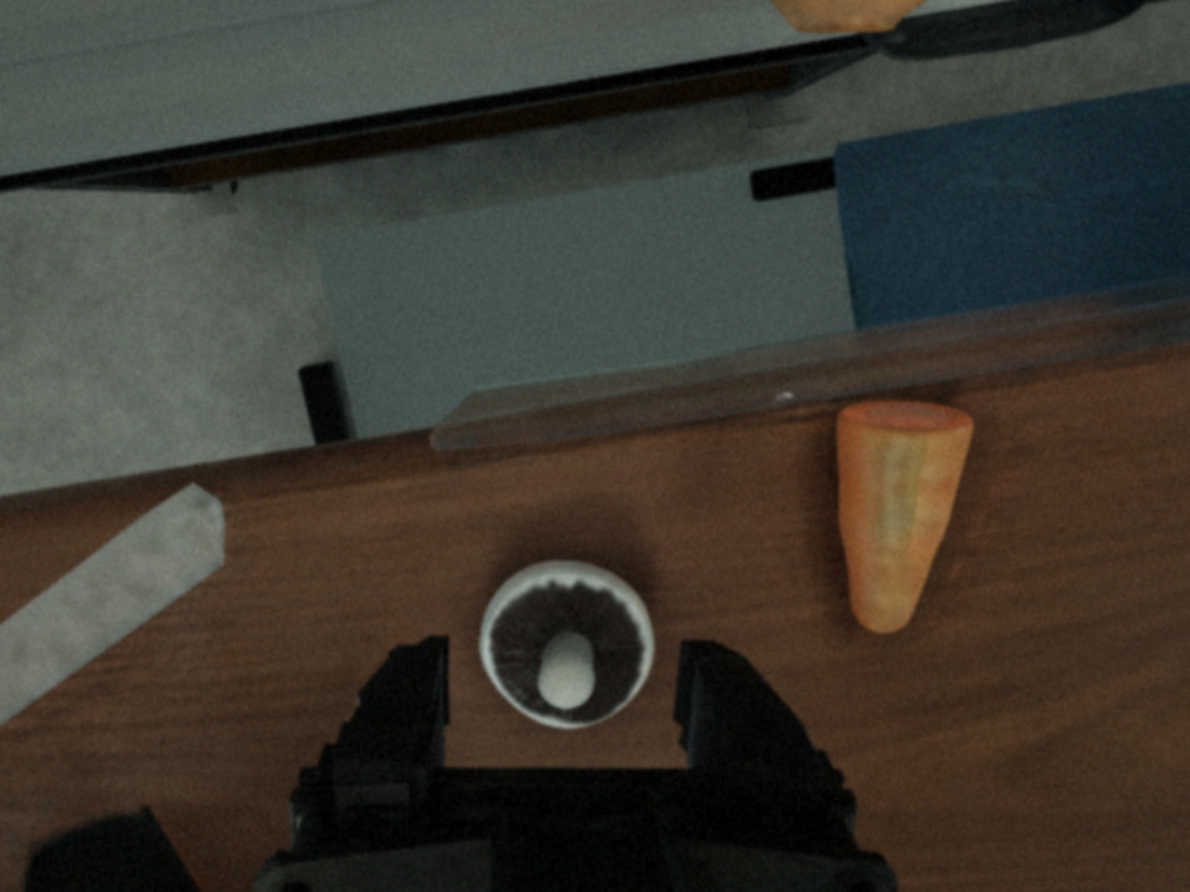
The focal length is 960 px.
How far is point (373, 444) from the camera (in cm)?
26.1
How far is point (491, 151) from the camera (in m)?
0.854
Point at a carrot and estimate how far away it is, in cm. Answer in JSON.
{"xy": [921, 440], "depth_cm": 21.8}
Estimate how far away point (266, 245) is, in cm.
87.7
